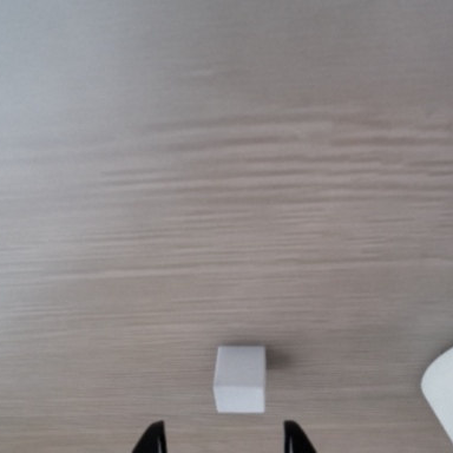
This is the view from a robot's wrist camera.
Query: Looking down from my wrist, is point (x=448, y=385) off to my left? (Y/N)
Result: N
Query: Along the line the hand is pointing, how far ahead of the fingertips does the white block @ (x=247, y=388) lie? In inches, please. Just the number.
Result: 0.3
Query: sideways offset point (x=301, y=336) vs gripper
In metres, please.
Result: 0.025 to the right
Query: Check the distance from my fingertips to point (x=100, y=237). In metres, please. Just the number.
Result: 0.083
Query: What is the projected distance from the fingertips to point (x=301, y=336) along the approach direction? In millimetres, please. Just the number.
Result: 23
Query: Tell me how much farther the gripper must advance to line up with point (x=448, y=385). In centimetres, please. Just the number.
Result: 1.6
